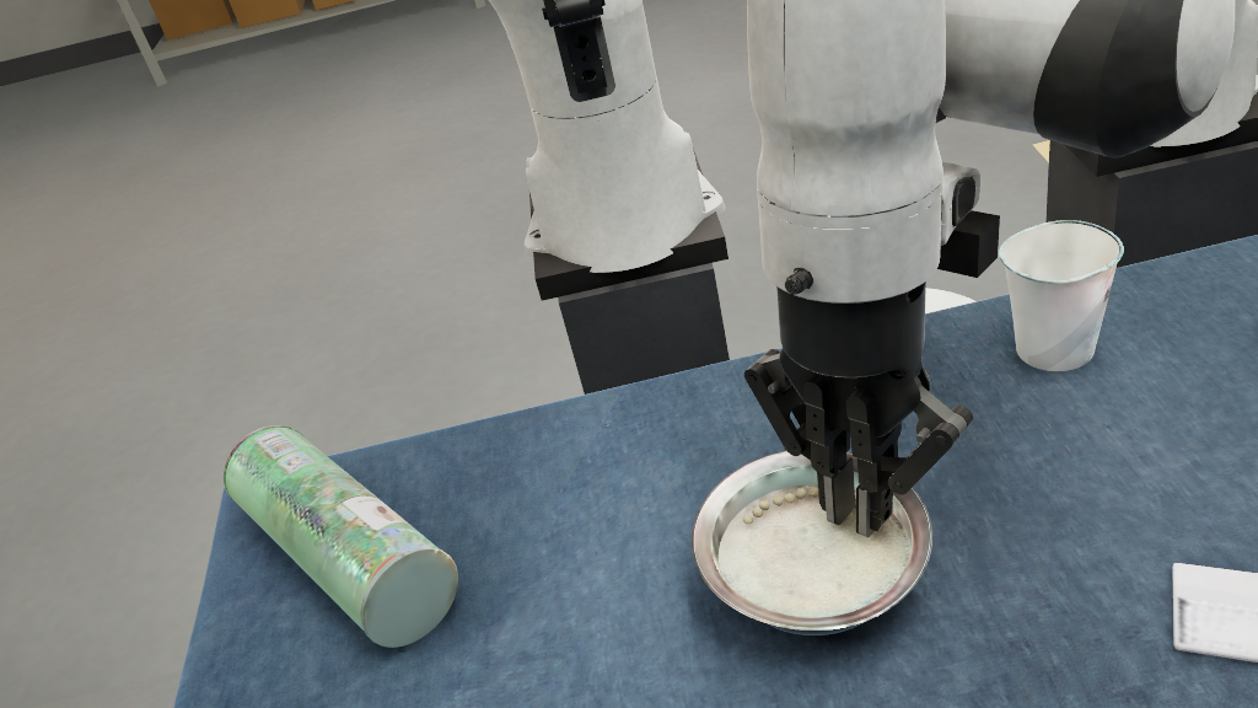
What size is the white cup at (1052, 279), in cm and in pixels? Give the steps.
Actual size ≈ 10.4 cm
Edges: (1028, 364), (1070, 220)
Size in the image = √((1070 - 1028)² + (364 - 220)²) = 150 px
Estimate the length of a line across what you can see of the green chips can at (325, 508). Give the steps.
Actual size ≈ 6.3 cm
Edges: (286, 552), (352, 478)
Size in the image = √((352 - 286)² + (552 - 478)²) = 99 px
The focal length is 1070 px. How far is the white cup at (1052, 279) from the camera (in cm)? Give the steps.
Distance = focal length · actual size / size in the image = 1070 · 10.4 / 150 = 74.2 cm
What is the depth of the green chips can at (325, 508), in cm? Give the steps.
Distance = focal length · actual size / size in the image = 1070 · 6.3 / 99 = 68.1 cm
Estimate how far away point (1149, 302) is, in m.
0.790
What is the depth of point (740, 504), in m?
0.667
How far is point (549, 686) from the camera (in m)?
0.624
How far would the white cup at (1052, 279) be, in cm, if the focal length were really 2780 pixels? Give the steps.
Distance = focal length · actual size / size in the image = 2780 · 10.4 / 150 = 192.7 cm
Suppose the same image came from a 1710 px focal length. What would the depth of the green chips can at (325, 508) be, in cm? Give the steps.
Distance = focal length · actual size / size in the image = 1710 · 6.3 / 99 = 108.8 cm
